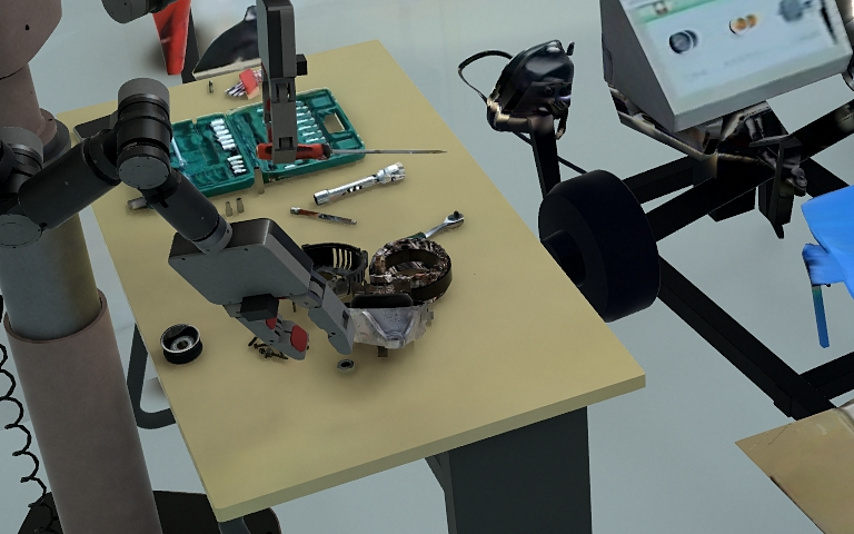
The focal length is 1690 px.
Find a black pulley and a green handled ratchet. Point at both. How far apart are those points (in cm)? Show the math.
Black pulley: pixel (177, 355), depth: about 253.0 cm
Green handled ratchet: pixel (452, 219), depth: about 277.4 cm
Offset in the image plane: about 46.5 cm
Depth offset = 277.4 - 253.0 = 24.4 cm
Straight-line distance = sqrt(offset in the image plane^2 + depth offset^2) = sqrt(46.5^2 + 24.4^2) = 52.5 cm
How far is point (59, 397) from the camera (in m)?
2.557
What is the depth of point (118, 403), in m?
2.623
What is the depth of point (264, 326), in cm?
215.4
